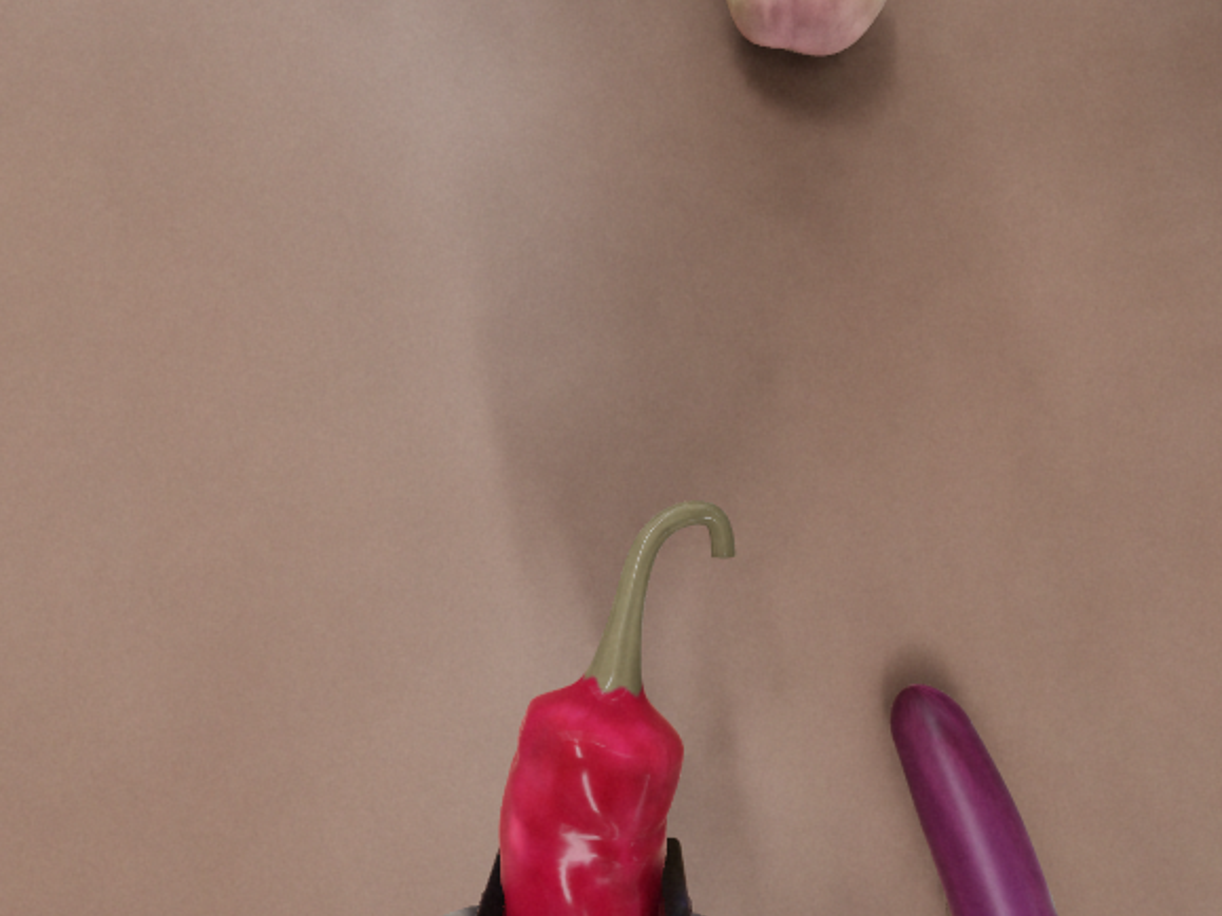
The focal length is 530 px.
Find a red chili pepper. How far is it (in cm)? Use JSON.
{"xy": [568, 885], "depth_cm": 11.5}
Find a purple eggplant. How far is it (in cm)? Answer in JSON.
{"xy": [942, 765], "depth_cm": 21.4}
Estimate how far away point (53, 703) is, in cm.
26.1
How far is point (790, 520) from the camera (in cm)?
25.7
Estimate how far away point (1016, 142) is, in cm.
27.0
